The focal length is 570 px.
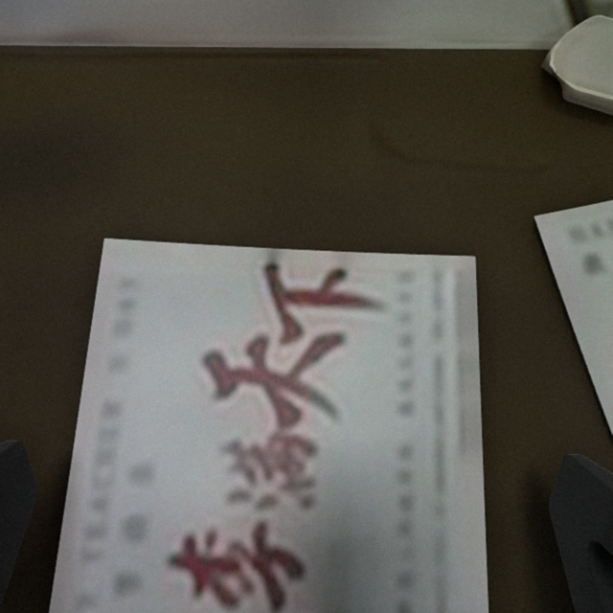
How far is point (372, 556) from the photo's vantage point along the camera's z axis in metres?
0.12

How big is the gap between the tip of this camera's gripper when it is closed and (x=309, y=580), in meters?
0.03

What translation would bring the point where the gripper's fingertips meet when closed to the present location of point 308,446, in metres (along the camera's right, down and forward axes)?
(0.003, 0.000, 0.020)

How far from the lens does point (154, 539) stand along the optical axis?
12.1cm

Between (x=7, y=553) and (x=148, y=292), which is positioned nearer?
(x=7, y=553)

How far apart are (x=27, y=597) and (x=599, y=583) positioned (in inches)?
4.36

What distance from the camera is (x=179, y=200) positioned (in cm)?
14.4

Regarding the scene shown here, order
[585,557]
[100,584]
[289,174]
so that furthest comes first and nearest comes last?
1. [289,174]
2. [100,584]
3. [585,557]

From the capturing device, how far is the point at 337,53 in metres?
0.16

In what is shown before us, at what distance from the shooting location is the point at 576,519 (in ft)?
0.32

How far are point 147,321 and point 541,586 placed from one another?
0.347 feet

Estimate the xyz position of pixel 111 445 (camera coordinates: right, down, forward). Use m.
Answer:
(-0.043, 0.031, 0.125)

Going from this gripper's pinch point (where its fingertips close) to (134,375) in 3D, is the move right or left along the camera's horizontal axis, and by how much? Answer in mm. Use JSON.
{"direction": "left", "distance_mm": 37}

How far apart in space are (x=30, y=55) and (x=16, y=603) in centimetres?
13.7

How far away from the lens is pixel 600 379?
13.3cm

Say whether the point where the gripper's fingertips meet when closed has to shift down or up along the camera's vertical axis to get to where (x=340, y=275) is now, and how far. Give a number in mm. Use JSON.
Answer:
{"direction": "up", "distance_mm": 39}

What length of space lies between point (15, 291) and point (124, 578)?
2.79 inches

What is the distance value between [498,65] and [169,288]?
0.361ft

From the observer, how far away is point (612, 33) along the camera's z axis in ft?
0.49

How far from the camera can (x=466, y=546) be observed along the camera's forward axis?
12.2cm

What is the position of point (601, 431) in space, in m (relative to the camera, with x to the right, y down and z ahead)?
(0.069, 0.029, 0.132)

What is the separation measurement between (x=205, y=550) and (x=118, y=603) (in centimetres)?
2.0

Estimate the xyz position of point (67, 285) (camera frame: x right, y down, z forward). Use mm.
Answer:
(-58, -5, 137)

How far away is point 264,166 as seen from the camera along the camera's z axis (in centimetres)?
14.8

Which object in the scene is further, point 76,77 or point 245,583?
point 76,77

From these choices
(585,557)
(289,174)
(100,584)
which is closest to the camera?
(585,557)
